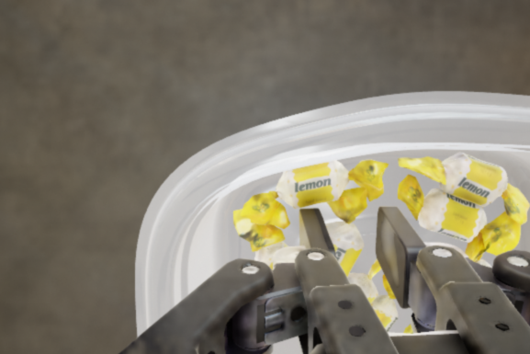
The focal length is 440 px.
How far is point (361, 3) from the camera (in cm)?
15.5
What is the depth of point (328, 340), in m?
0.086
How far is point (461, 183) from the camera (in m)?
0.163
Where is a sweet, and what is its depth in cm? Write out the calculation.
Pixel: (447, 206)
Edges: (397, 193), (518, 240)
Size in the image = √((518 - 397)² + (240 - 193)²) = 130 px
Actual size ≈ 5.1 cm
Depth = focal length × actual size / size in the image = 440 × 5.1 / 130 = 17.3 cm
